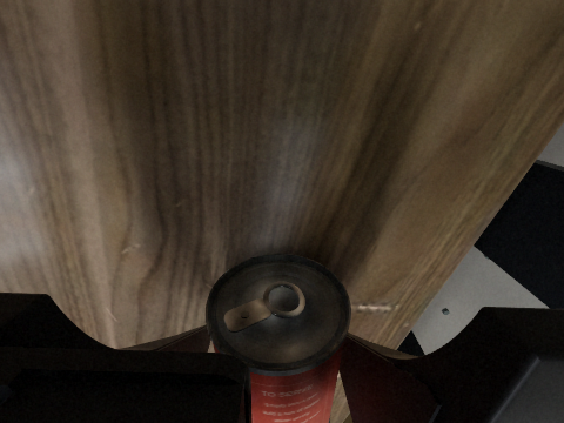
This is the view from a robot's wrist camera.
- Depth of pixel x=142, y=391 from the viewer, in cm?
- I'd estimate 3.1 centimeters.
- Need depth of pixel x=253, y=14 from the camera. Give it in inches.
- About 3.6 inches from the camera.
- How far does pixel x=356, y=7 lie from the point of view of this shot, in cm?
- Its depth is about 9.1 centimeters.
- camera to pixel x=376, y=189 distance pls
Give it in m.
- 0.126 meters or so.
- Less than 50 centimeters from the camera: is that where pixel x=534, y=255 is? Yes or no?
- yes
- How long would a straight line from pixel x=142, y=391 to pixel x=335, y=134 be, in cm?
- 11.0 centimeters
